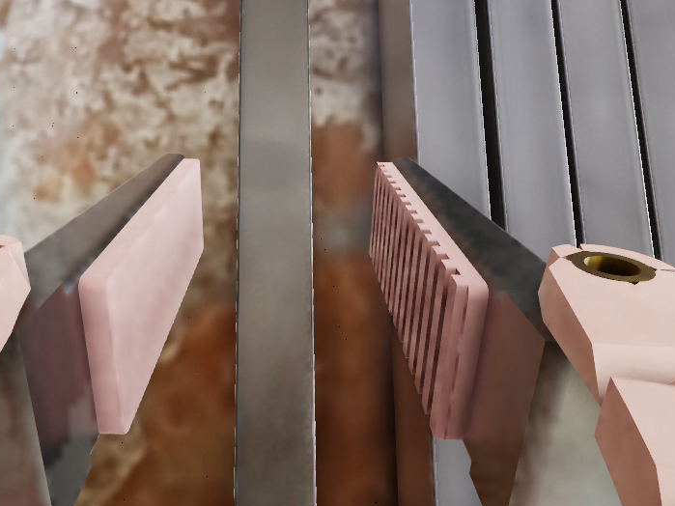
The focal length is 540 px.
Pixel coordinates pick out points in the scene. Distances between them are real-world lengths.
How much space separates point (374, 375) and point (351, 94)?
0.306 feet

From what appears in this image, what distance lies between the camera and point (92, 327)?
52 mm

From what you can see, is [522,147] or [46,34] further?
[46,34]

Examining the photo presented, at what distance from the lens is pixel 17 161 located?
164 mm

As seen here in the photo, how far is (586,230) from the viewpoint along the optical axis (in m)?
0.14

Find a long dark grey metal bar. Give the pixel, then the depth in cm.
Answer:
[270,232], 13.0 cm

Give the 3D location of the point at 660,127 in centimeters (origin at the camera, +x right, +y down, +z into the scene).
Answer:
(8.5, -3.4, 15.2)

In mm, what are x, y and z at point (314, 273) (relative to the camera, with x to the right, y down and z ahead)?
(-8, 6, 171)

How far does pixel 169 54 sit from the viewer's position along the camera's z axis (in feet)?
0.58

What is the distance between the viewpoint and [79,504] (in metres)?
0.15

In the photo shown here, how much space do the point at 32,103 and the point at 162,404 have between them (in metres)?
0.11

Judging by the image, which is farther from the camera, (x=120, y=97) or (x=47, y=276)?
(x=120, y=97)

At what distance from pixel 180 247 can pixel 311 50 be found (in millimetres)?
121

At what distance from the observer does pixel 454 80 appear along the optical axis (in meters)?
0.15

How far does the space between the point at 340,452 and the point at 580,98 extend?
4.75 inches

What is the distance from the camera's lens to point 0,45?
0.17 metres

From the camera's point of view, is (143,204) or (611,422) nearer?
(611,422)

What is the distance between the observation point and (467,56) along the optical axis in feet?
0.49
